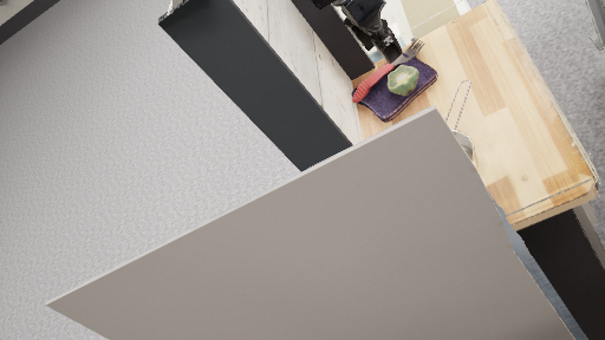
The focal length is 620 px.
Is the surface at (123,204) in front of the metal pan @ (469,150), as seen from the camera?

No

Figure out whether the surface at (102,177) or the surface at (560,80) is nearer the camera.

The surface at (560,80)

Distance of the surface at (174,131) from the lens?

2.29m

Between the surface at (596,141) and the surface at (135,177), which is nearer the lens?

The surface at (596,141)

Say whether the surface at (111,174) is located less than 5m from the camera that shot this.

Yes

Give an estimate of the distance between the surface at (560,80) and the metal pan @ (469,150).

0.78m

